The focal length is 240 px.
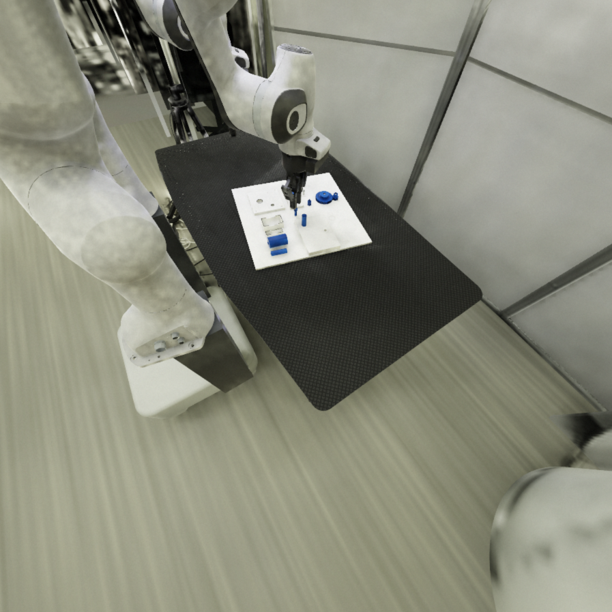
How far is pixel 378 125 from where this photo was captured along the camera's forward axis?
4.812ft

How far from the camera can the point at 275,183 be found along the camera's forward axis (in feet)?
2.992

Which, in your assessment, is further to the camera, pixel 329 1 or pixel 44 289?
pixel 44 289

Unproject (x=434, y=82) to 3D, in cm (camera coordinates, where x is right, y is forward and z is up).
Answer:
(61.9, 121.8, 106.3)

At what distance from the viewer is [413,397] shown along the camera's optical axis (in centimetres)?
125.6

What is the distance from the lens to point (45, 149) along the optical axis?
27.4cm

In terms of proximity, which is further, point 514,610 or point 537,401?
point 537,401

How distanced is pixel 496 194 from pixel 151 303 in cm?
159.0

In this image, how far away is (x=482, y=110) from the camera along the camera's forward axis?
3.732 feet

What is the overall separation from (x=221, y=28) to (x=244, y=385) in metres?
1.239

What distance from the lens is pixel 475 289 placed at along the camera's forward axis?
2.321ft

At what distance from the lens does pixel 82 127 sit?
276 mm

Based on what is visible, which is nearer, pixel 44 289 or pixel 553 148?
pixel 553 148

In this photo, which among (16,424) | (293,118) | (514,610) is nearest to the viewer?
(293,118)

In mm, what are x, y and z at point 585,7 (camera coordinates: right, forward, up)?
(855, 796, 908)

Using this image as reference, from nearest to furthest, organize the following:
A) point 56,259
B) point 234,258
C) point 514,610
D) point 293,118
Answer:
point 293,118, point 234,258, point 514,610, point 56,259

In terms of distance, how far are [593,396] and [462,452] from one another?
830 millimetres

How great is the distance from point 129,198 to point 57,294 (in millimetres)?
1810

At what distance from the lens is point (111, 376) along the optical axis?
123.8cm

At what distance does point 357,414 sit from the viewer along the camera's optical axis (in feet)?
3.930

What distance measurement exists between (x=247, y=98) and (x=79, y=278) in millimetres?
1765

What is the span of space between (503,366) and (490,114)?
4.196 feet

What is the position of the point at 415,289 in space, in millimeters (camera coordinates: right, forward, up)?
(319, 698, 40)
